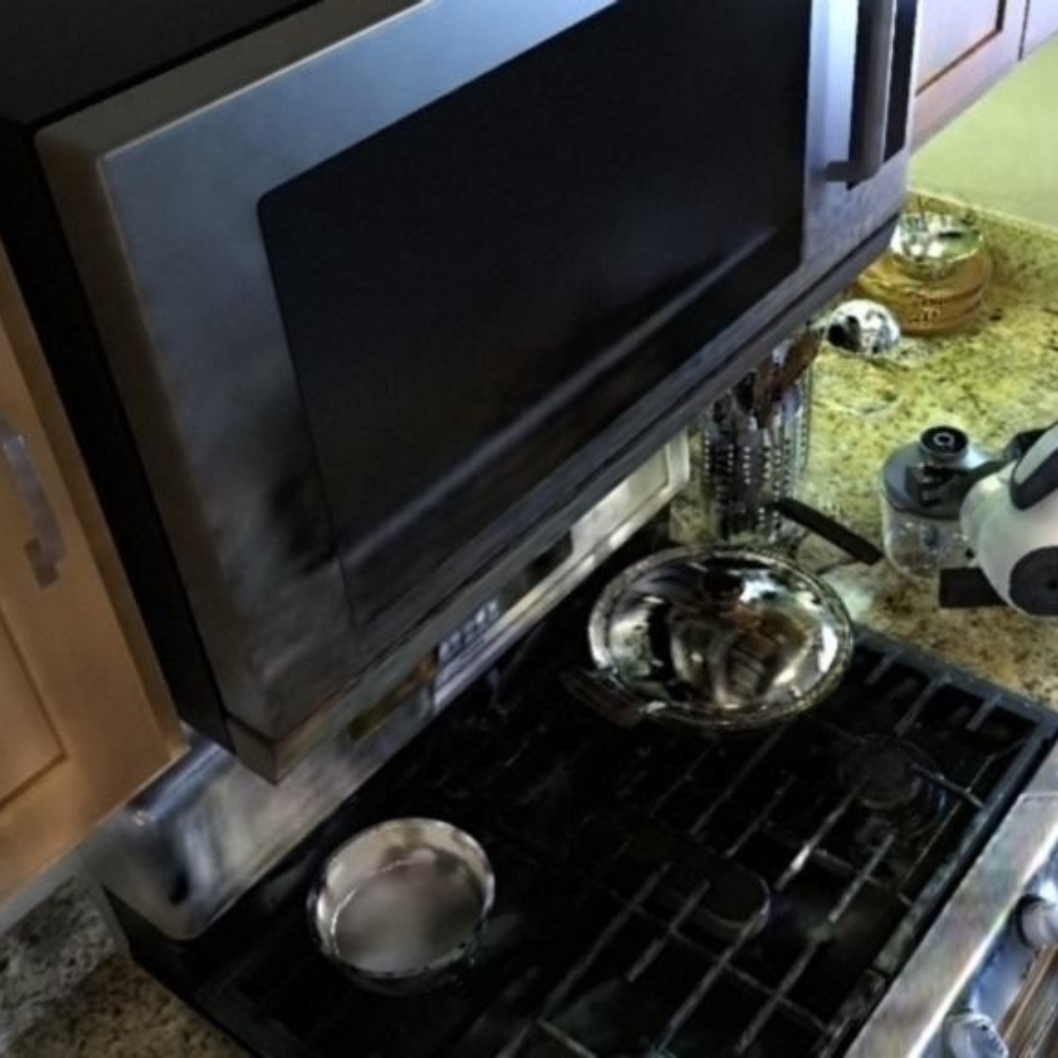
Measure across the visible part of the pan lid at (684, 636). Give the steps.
Real size ≈ 27.3 cm
Edge pixels: (587, 636), (850, 636)
Size in pixels = 850 - 587 = 263 px
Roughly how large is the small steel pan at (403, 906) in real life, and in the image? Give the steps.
Real size ≈ 16.8 cm
Edge pixels: (339, 968), (470, 837)
Size in pixels = sqrt((470 - 339)^2 + (968 - 837)^2) = 185 px
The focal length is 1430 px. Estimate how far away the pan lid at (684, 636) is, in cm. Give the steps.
Distance = focal length * real size / size in pixels = 1430 * 27.3 / 263 = 148.4 cm
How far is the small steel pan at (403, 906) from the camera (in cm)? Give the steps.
Distance = focal length * real size / size in pixels = 1430 * 16.8 / 185 = 129.9 cm
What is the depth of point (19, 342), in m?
0.692
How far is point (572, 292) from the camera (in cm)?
89.1
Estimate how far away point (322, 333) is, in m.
0.726
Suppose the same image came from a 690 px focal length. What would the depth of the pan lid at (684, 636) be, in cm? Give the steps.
Distance = focal length * real size / size in pixels = 690 * 27.3 / 263 = 71.6 cm
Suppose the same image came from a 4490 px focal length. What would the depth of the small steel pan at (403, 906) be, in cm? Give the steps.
Distance = focal length * real size / size in pixels = 4490 * 16.8 / 185 = 407.7 cm
